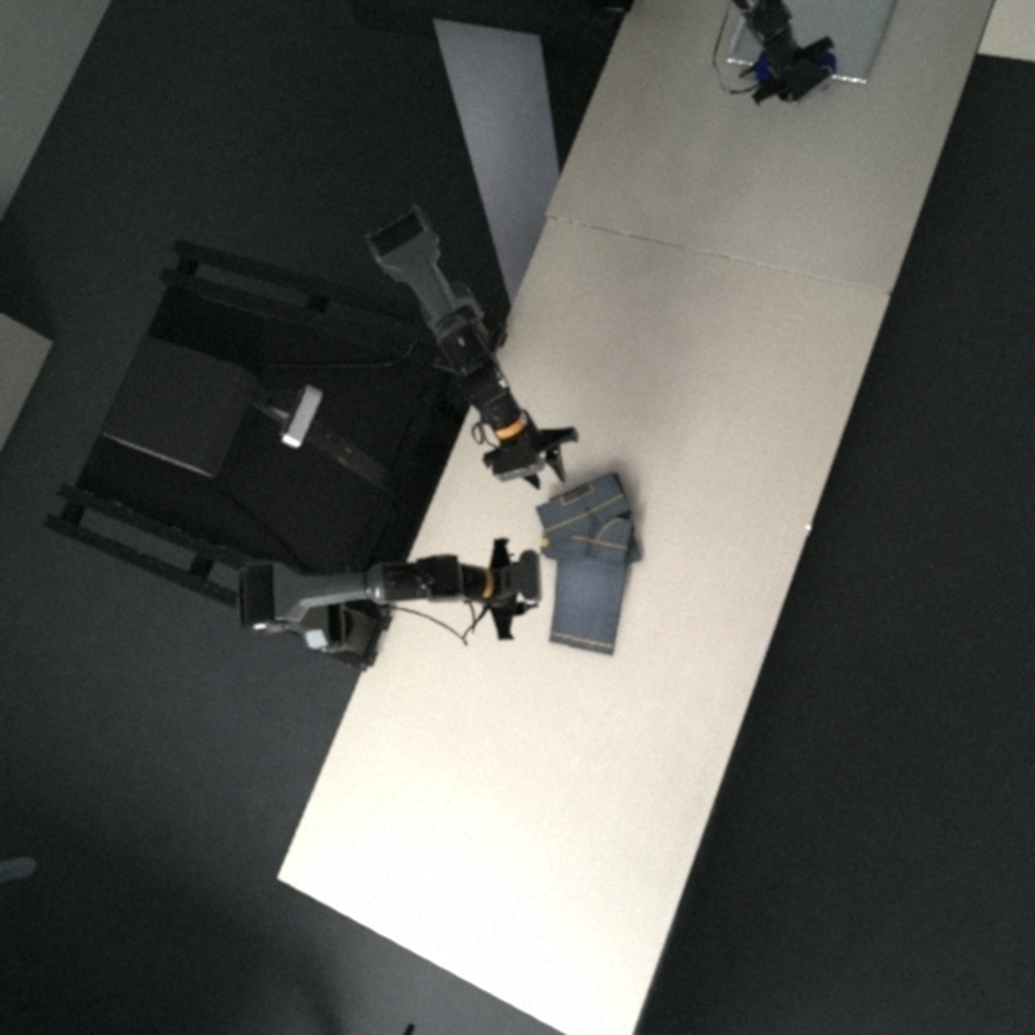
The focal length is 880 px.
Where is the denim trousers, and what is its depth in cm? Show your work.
Position in the image: (582, 545)
Edges: (583, 483), (600, 653)
Span in pixels = sqrt((600 - 583)^2 + (653 - 483)^2) = 171 px
Real span: about 30.7 cm
Distance from the camera = focal length * real span / span in pixels = 880 * 30.7 / 171 = 158.0 cm
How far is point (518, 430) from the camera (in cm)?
133.6
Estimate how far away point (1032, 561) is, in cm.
210.2
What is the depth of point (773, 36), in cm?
149.9
